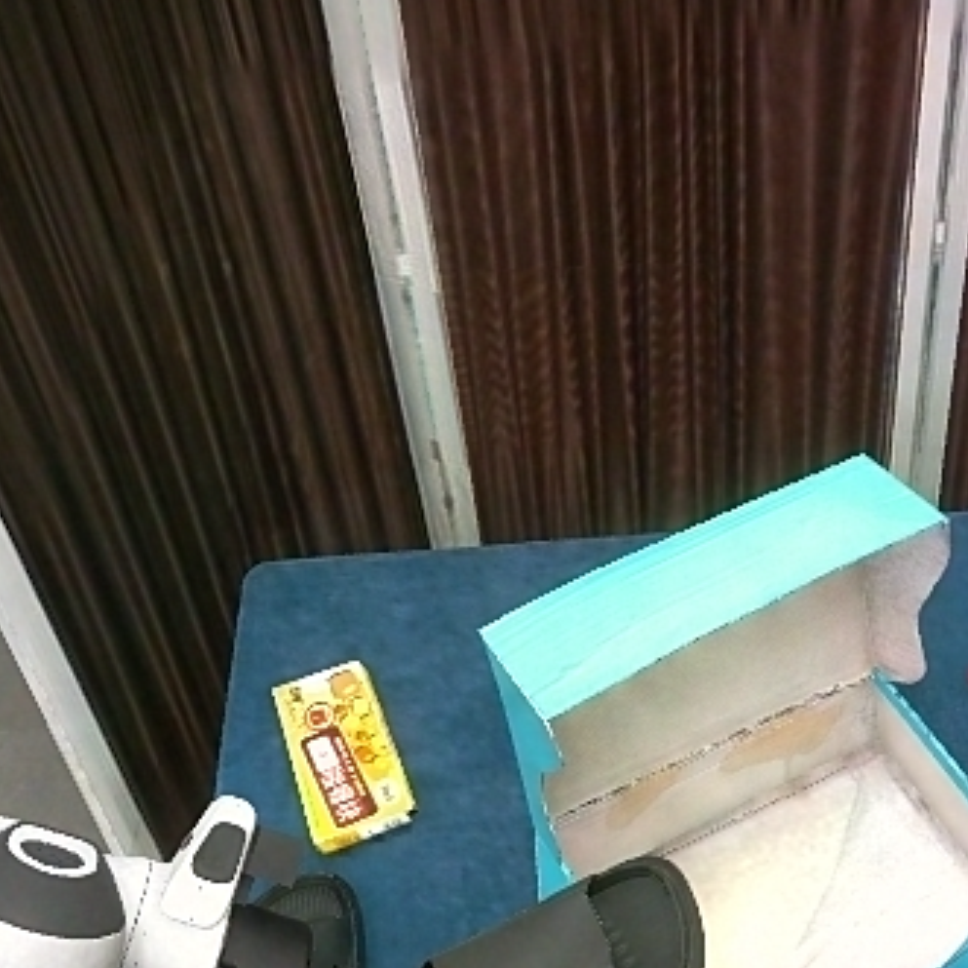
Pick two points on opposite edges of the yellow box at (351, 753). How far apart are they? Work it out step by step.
Real span ≈ 7.9 cm
Edge pixels: (295, 772), (391, 740)
Span in pixels = √((391 - 295)² + (772 - 740)²) = 101 px
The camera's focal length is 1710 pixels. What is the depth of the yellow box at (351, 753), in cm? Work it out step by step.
Distance from the camera = focal length · real span / span in pixels = 1710 · 7.9 / 101 = 133.8 cm
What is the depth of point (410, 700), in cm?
138.9
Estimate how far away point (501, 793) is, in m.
1.315
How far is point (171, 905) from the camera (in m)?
0.879
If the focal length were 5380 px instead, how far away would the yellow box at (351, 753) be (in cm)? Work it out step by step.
Distance from the camera = focal length · real span / span in pixels = 5380 · 7.9 / 101 = 420.8 cm
